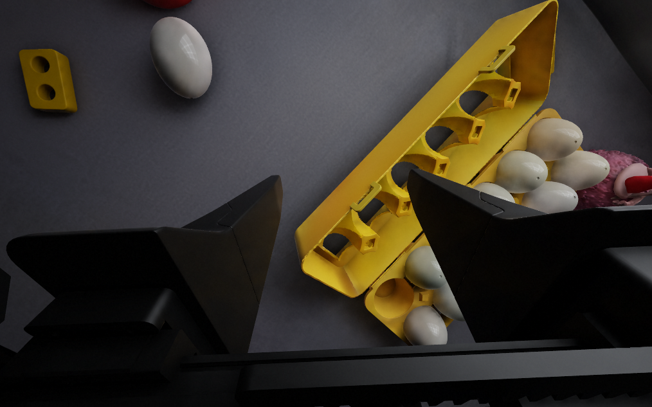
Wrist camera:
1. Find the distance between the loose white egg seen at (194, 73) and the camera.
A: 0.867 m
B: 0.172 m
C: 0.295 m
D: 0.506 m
B
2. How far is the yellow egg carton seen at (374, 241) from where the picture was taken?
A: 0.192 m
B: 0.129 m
A
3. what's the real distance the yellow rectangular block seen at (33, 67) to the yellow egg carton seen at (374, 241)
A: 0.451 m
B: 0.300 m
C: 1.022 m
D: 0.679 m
B
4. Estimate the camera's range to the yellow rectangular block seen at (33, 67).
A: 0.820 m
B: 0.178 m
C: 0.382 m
B
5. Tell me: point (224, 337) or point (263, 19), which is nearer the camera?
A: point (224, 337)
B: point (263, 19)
A
